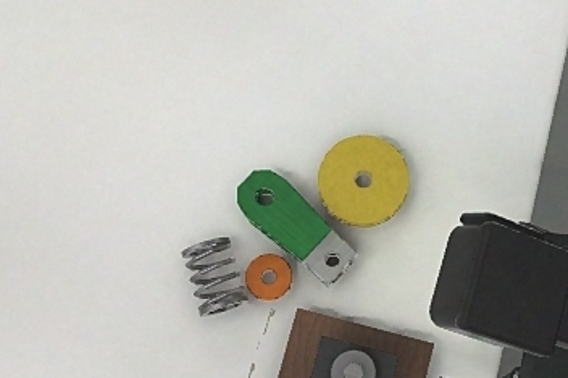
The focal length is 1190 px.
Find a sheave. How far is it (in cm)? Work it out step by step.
Location: (350, 165)
Endpoints: (363, 134), (363, 227)
Size in the image = 227 - 134 = 93 px
Real size: about 5.8 cm
Depth = focal length * real size / size in the image = 1190 * 5.8 / 93 = 74.2 cm
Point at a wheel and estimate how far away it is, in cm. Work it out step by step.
Location: (257, 273)
Endpoints: (251, 260), (285, 293)
Size in the image = sqrt((285 - 251)^2 + (293 - 260)^2) = 47 px
Real size: about 2.8 cm
Depth = focal length * real size / size in the image = 1190 * 2.8 / 47 = 70.9 cm
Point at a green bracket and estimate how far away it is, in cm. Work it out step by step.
Location: (294, 238)
Endpoints: (245, 178), (341, 275)
Size in the image = sqrt((341 - 245)^2 + (275 - 178)^2) = 136 px
Real size: about 8.2 cm
Depth = focal length * real size / size in the image = 1190 * 8.2 / 136 = 71.8 cm
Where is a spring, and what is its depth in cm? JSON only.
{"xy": [205, 310], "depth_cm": 69.2}
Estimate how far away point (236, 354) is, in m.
0.713
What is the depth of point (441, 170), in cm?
75.1
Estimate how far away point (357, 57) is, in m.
0.763
